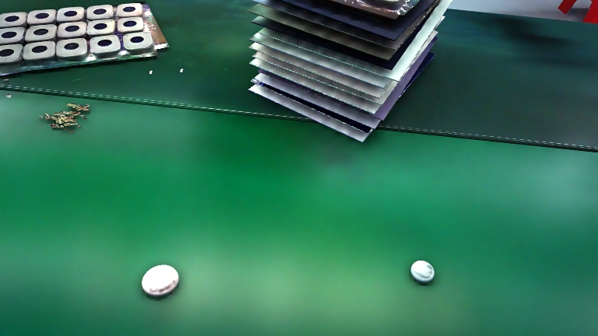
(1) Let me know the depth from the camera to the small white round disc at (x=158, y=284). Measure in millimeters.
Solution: 326 mm
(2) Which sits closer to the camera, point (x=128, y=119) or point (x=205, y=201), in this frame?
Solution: point (x=205, y=201)
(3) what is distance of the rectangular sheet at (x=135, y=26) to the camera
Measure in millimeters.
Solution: 585 mm
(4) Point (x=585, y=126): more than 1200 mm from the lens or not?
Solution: no
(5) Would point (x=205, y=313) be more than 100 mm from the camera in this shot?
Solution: yes
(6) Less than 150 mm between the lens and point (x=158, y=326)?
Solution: no
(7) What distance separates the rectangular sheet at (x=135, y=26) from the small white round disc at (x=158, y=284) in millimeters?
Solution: 418 mm
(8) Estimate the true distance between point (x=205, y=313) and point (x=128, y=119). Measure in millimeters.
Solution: 262 mm
